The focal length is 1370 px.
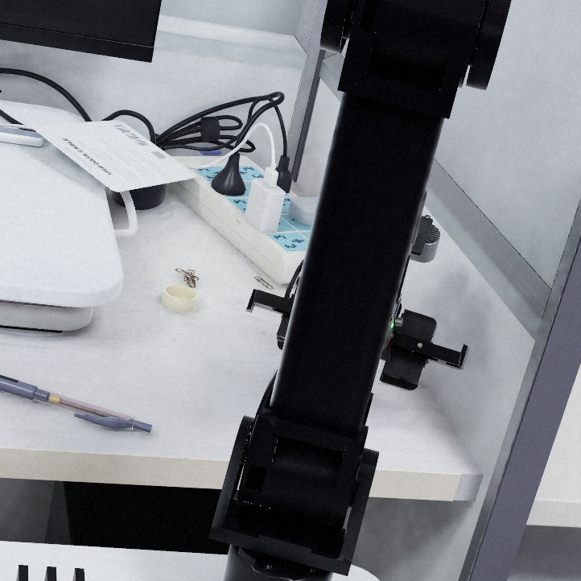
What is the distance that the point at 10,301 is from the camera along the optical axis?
1099 mm

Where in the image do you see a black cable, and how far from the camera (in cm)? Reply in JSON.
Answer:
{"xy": [55, 86], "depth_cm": 142.6}

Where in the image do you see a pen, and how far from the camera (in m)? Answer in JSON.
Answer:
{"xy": [2, 383], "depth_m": 1.012}

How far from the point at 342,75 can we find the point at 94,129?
75.3 centimetres

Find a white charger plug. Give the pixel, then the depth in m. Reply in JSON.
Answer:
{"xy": [263, 212], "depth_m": 1.313}

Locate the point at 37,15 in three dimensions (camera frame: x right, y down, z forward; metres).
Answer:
(-0.244, -0.265, 1.328)

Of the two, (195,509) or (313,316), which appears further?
(195,509)

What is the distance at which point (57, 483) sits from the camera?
5.217ft

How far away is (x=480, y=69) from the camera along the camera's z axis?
659 millimetres

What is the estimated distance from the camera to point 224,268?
4.280 feet

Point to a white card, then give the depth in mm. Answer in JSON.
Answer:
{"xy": [127, 156], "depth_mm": 1351}

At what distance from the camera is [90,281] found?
1087mm

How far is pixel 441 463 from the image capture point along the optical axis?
1.060 m

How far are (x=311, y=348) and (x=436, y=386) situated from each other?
1.453 ft

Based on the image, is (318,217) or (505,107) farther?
(505,107)

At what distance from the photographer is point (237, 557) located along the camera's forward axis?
76.7 centimetres

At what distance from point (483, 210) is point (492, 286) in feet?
0.272

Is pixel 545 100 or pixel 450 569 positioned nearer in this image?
pixel 545 100

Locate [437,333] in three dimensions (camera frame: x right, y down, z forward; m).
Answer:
(0.124, 0.036, 1.162)

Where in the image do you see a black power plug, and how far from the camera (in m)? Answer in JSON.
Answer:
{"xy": [233, 180], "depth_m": 1.388}

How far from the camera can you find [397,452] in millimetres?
1061

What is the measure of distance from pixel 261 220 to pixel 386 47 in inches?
26.10
